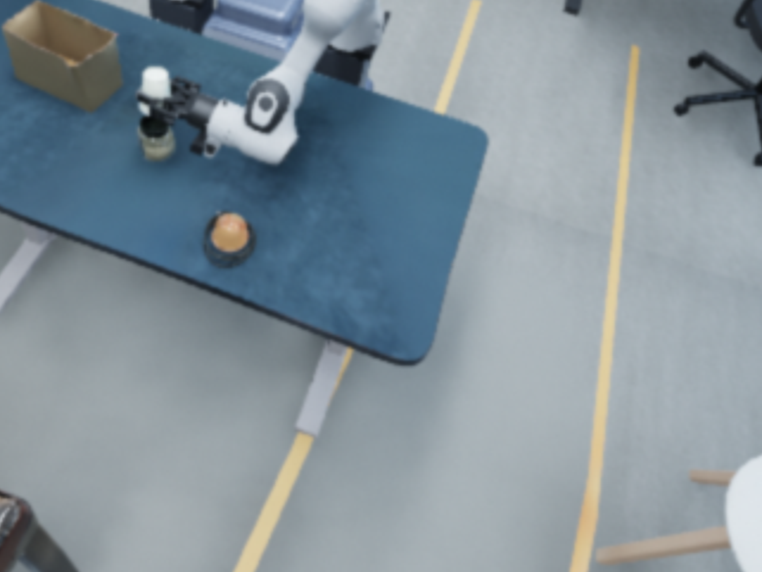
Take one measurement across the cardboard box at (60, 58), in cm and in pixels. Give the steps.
True span ~ 20.1 cm
Endpoints: (45, 92), (80, 16)
Span in the image = sqrt((80 - 45)**2 + (92 - 16)**2) = 84 px
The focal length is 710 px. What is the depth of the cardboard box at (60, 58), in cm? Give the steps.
Distance from the camera = focal length * true span / span in the image = 710 * 20.1 / 84 = 169.9 cm
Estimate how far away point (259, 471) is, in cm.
199.1
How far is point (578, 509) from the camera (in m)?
2.01
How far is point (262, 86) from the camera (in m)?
1.42
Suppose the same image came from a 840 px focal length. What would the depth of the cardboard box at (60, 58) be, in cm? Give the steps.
Distance from the camera = focal length * true span / span in the image = 840 * 20.1 / 84 = 201.0 cm
